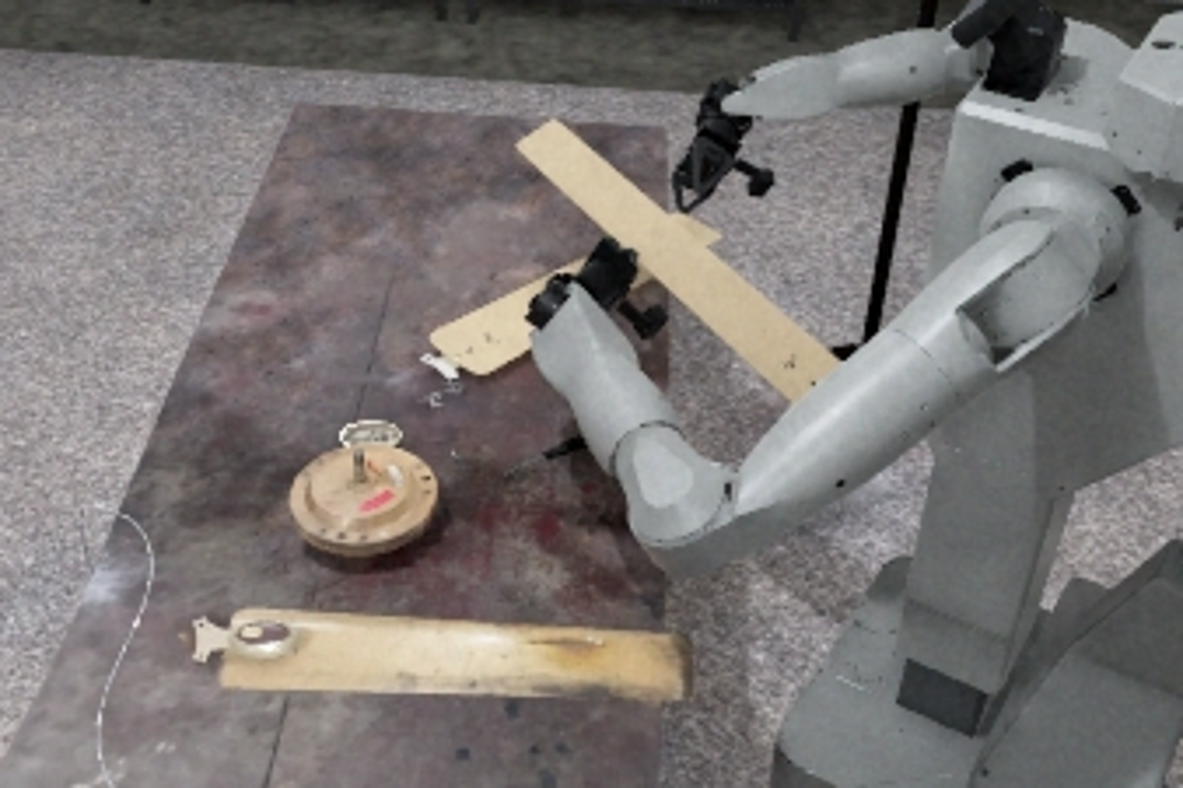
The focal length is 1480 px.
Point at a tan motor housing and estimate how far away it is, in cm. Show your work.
Location: (383, 509)
Opposite edges: (290, 500), (436, 500)
Size in the image = 436 - 290 = 146 px
Real size ≈ 19.3 cm
Depth = focal length * real size / size in the image = 1480 * 19.3 / 146 = 195.6 cm
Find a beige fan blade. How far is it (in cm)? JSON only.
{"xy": [743, 306], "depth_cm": 210.8}
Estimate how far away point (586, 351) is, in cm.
178.0
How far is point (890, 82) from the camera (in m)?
2.205
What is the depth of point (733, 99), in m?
2.236
